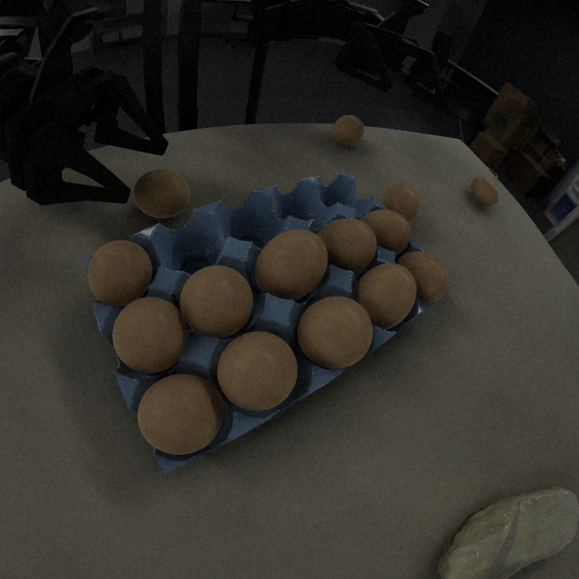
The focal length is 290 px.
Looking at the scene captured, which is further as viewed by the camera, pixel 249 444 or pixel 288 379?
pixel 249 444

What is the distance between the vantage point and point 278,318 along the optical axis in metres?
0.15

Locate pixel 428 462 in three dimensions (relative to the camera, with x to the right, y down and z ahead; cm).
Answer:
(10.1, 12.5, 16.6)

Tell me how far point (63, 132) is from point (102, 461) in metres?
0.20

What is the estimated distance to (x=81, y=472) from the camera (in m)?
0.12

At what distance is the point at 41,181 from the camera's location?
0.14m

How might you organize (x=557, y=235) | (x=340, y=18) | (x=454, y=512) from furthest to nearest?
(x=557, y=235) → (x=340, y=18) → (x=454, y=512)

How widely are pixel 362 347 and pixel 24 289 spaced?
0.839ft

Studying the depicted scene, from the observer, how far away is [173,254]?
19.7 centimetres

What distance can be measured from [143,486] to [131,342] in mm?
92

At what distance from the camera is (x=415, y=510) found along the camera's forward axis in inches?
5.73

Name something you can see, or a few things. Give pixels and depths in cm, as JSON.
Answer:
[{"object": "brown egg", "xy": [162, 185], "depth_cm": 19.5}]

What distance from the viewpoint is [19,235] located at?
0.606 ft

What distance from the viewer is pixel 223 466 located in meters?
0.14

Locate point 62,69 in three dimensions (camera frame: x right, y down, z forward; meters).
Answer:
(-0.159, -0.155, 0.114)

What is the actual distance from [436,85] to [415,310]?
32.5 centimetres

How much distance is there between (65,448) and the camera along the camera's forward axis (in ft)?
0.40

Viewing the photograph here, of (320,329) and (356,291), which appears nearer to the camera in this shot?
(320,329)
